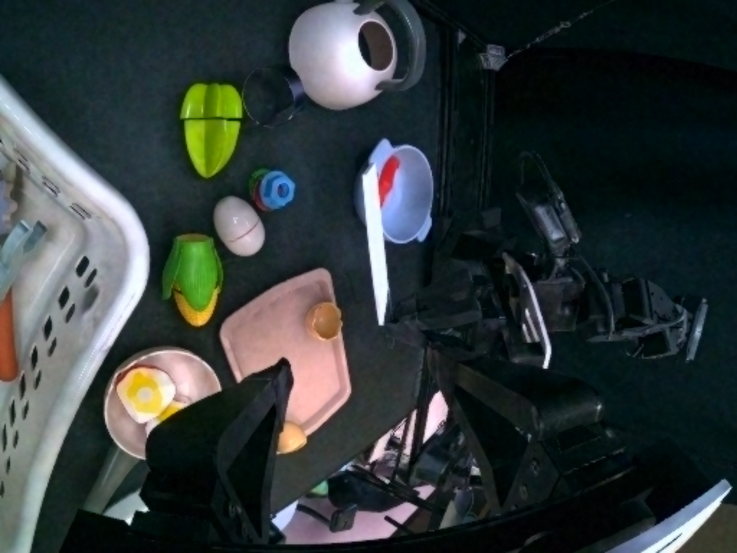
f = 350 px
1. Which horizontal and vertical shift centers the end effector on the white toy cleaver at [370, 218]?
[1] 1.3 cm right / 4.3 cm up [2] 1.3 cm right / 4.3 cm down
[1]
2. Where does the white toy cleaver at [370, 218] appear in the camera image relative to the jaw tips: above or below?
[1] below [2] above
[2]
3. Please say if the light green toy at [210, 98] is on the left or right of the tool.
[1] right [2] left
[2]
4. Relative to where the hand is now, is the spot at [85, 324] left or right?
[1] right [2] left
[2]
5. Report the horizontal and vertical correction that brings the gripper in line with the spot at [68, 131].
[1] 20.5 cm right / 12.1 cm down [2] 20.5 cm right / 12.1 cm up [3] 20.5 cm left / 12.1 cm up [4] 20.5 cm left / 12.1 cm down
[3]
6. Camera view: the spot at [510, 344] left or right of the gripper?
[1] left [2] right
[2]
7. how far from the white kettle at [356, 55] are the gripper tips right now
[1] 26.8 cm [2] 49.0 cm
[1]
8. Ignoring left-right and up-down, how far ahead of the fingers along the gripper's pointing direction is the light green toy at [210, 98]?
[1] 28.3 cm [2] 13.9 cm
[2]
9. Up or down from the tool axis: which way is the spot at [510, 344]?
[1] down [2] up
[1]
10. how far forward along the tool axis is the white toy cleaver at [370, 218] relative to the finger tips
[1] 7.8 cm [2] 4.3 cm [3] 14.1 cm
[1]
